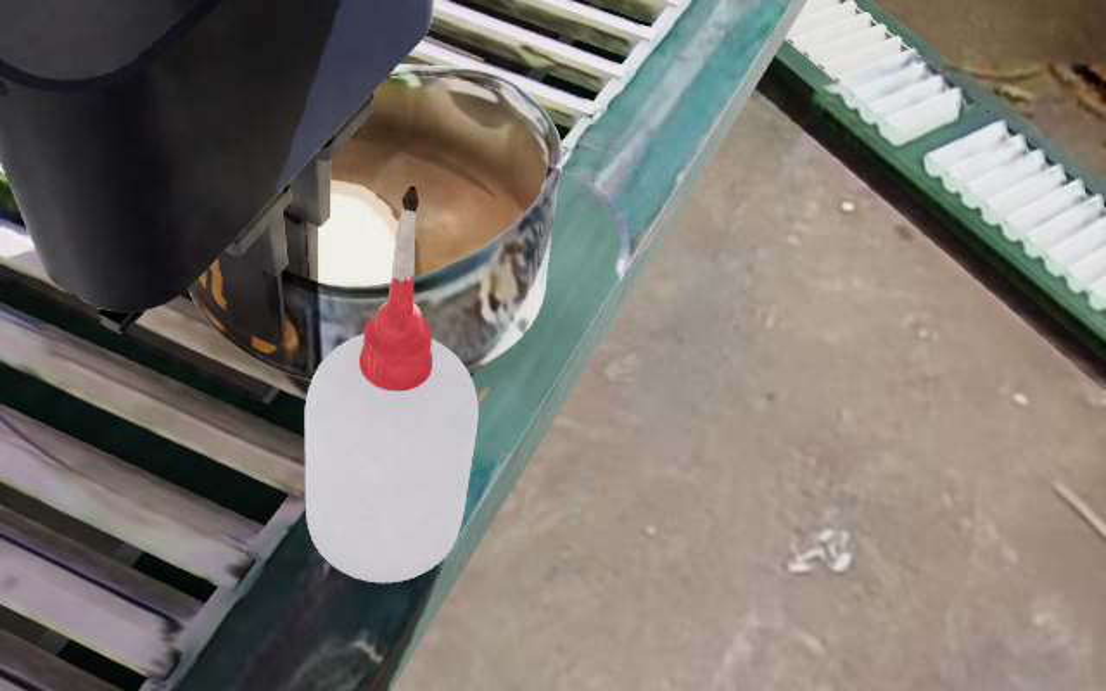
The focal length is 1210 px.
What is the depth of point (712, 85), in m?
0.659
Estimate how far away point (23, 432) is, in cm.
46.2
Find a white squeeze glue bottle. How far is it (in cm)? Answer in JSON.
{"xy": [417, 493], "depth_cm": 38.2}
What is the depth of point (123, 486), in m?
0.446
